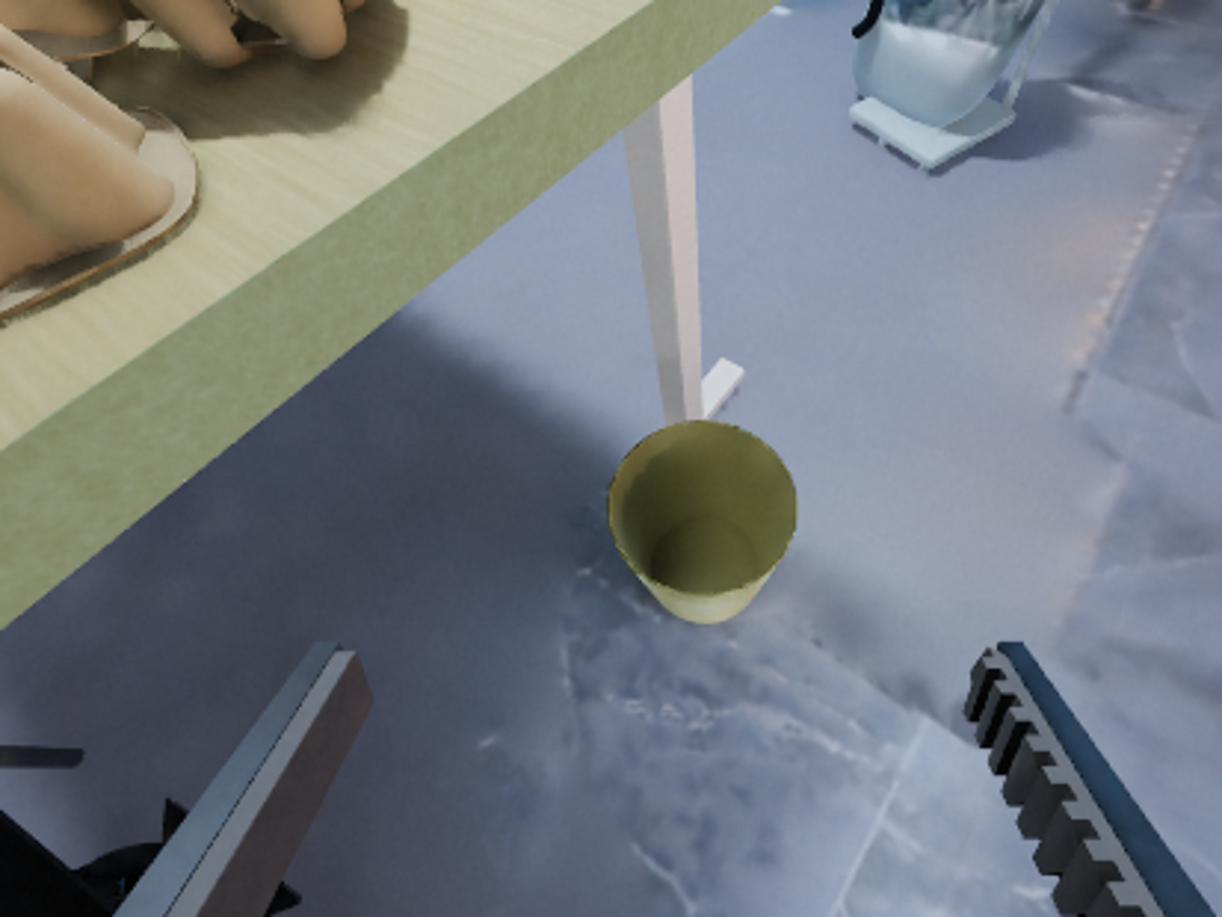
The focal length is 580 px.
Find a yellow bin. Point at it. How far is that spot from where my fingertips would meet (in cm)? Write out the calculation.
Where the fingertips would meet: at (669, 681), depth ≈ 8.9 cm
Yellow bin: at (702, 525), depth ≈ 91.5 cm
Ahead = object depth - fingertip depth = 91.5 - 8.9 = 82.6 cm
Right of the fingertips ≈ 4.1 cm
Down from the fingertips ≈ 13.0 cm
Straight-line distance = √(ahead² + right² + down²) = √(82.6² + 4.1² + 13.0²) = 83.7 cm
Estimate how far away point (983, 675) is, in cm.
8.4
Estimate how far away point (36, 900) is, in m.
0.442
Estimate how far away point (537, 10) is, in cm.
26.6
